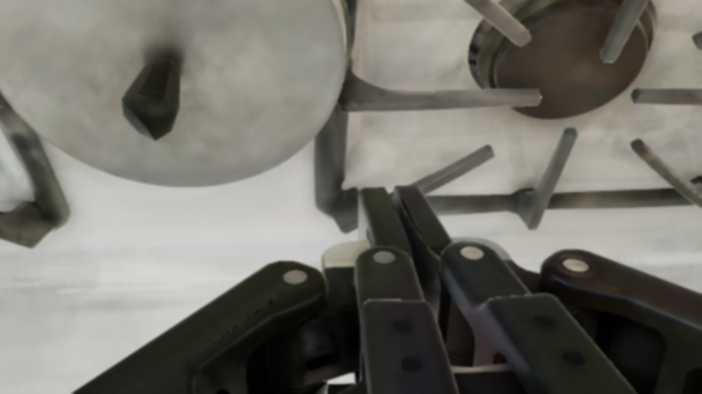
Question: Right or left: which way to slide the gripper toward the spot at pixel <30, 214>? Reply in plain English.
Answer: Left!

Question: Lateral shift needed to align the end effector with the spot at pixel <657, 108>? Reply in plain English.
Answer: Looks like 0.189 meters to the right.

Question: What is the depth gap between the gripper fingertips and the spot at pixel <8, 164>, along the approach direction only? Reply in plain English.
Answer: About 0.204 meters along the axis.

Question: Quick one: lateral offset from the jaws to the spot at pixel <8, 164>? Reply in plain English.
Answer: I'd say 0.183 meters to the left.

Question: How far forward of the tool tip is the spot at pixel <30, 214>, along the tool axis? Reply in plain English.
Answer: Roughly 0.202 meters.

